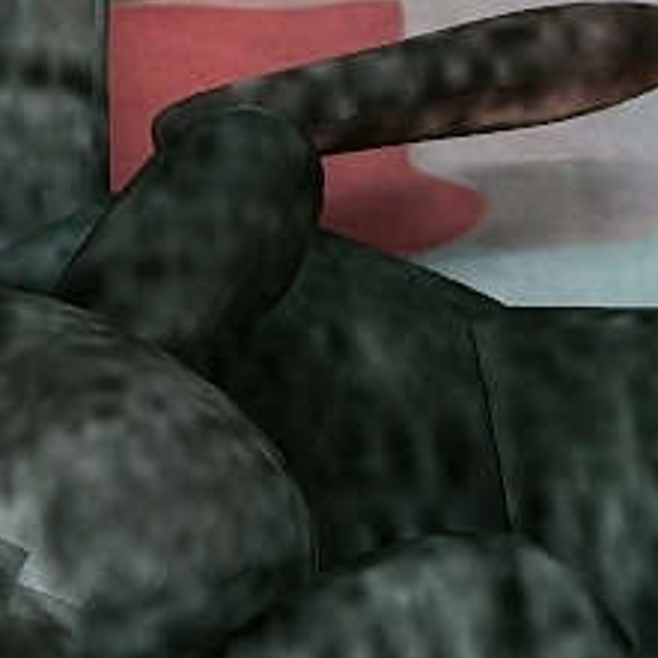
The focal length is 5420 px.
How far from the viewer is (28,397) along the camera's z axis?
0.462 meters

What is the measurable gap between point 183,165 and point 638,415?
0.160ft

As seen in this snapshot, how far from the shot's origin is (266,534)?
0.455 m

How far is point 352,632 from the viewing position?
45.0 cm

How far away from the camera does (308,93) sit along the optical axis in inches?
20.05

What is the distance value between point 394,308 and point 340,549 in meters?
0.034

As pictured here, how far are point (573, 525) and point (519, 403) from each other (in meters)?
0.016

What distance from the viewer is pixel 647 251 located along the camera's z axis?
1.748 ft

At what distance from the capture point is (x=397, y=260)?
508 mm

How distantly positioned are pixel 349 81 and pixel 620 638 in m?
0.077

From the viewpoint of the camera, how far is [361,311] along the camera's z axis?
49.6 centimetres

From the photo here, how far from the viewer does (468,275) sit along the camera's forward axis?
1.736ft

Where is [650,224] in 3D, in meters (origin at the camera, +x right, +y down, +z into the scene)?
(0.032, -0.010, 0.536)

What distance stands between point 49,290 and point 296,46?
69 millimetres

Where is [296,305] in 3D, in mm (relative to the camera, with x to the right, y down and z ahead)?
(-3, -2, 495)

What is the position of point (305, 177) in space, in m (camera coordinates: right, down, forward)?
(-0.002, -0.014, 0.500)

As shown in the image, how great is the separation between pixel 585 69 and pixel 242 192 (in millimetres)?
38

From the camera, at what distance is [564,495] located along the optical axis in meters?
0.477
